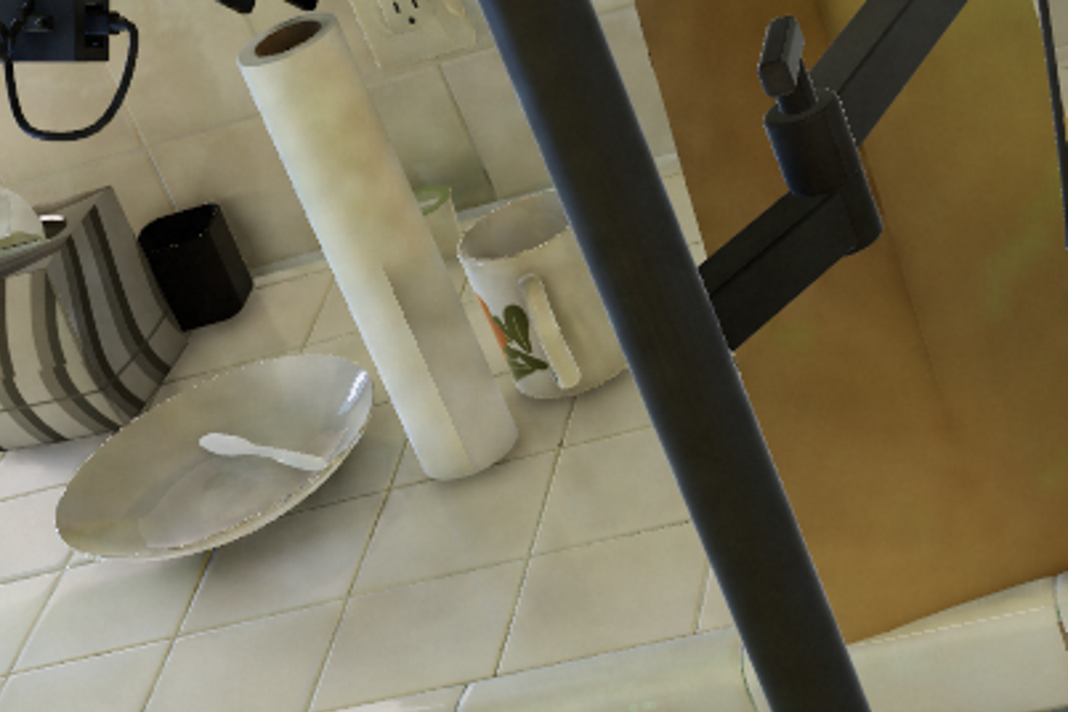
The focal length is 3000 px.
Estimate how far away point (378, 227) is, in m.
1.686
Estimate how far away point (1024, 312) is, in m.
1.386
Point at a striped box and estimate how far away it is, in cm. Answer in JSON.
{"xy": [54, 370], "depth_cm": 199.2}
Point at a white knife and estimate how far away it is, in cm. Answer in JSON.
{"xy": [216, 439], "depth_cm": 190.3}
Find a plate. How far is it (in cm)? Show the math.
Position in the image: (166, 498)
Edge pixels: (61, 539), (374, 383)
Size in the image = √((374 − 61)² + (539 − 383)²) = 350 px
True size ≈ 21.5 cm
Depth = focal length × true size / size in the image = 3000 × 21.5 / 350 = 184.3 cm
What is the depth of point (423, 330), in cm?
171.6
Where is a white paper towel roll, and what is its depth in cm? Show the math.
Position in the image: (418, 352)
Edge pixels: (279, 23), (478, 470)
Size in the image = √((478 − 279)² + (470 − 23)²) = 489 px
True size ≈ 28.4 cm
Depth = focal length × true size / size in the image = 3000 × 28.4 / 489 = 174.2 cm
